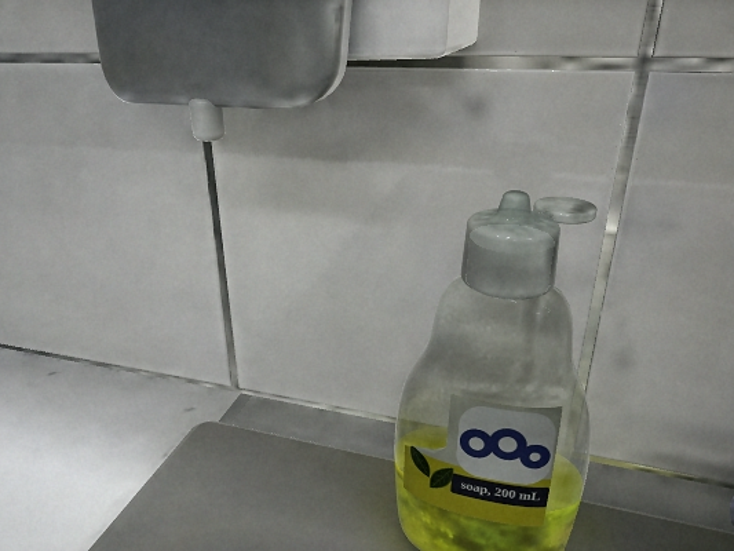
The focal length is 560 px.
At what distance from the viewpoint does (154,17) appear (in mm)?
152

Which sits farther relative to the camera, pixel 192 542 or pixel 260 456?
pixel 260 456

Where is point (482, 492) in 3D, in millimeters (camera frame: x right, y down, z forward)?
(44, 83, 218)

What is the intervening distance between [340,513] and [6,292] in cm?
28.4

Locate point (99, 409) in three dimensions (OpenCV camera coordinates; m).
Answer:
(-0.167, 0.084, 0.346)

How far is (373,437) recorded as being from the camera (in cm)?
32.5

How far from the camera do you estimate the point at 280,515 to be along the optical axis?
0.269m

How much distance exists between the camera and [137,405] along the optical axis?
35.0 cm

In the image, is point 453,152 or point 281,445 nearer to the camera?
point 453,152

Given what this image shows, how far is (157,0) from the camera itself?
0.150 metres

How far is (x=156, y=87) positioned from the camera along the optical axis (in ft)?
0.527

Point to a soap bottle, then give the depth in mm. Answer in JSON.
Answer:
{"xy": [457, 413], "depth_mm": 210}

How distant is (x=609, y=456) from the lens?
305 millimetres

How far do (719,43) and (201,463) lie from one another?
0.994 feet

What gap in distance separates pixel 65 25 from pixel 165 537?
0.860ft

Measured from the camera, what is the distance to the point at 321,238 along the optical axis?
30.0 centimetres

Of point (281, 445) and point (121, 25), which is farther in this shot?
point (281, 445)

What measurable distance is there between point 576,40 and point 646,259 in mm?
101
